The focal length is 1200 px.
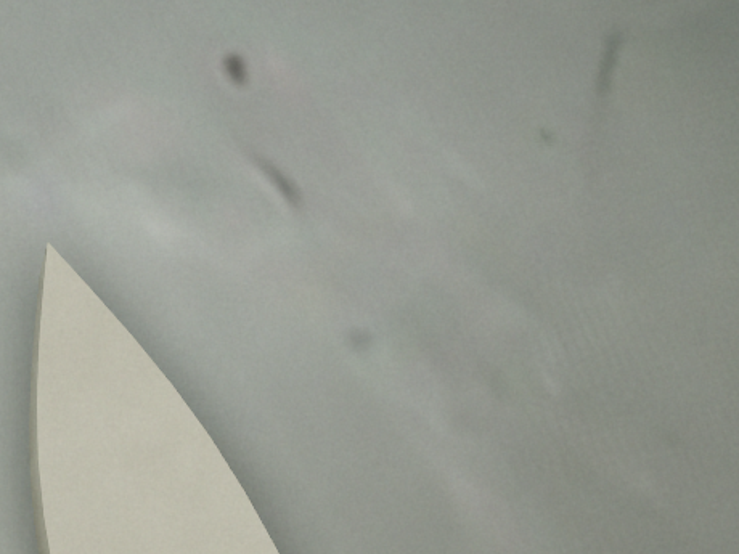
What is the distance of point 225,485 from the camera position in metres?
0.121

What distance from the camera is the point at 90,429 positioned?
118 millimetres

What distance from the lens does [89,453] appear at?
117 millimetres

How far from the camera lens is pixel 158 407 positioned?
0.121 m
